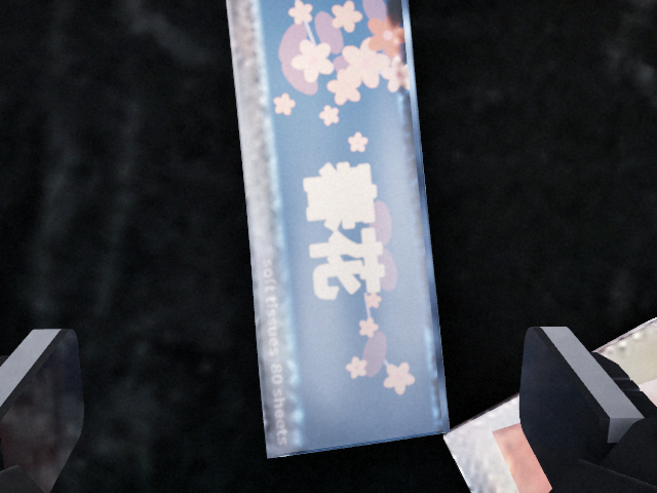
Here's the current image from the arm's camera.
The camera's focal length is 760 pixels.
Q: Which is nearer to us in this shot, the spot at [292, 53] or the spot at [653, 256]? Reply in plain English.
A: The spot at [292, 53] is closer.
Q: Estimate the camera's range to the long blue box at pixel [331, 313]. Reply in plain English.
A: Around 20.2 centimeters.
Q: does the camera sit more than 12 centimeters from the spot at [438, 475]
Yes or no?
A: Yes
